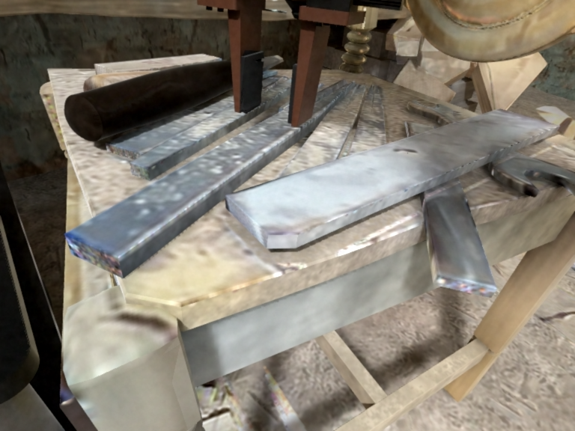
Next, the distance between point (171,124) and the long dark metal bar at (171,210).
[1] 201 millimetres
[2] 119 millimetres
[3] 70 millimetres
2
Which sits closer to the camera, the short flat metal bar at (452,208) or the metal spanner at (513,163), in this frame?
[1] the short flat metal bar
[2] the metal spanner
1
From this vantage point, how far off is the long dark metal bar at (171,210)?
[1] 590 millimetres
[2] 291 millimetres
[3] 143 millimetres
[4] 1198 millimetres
3
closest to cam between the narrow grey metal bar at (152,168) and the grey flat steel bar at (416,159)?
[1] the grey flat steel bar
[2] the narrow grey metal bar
2
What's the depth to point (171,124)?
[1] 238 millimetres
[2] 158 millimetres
1
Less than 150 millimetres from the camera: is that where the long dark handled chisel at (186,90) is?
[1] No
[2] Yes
1
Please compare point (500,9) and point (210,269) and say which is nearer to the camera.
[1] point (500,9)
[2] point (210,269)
2
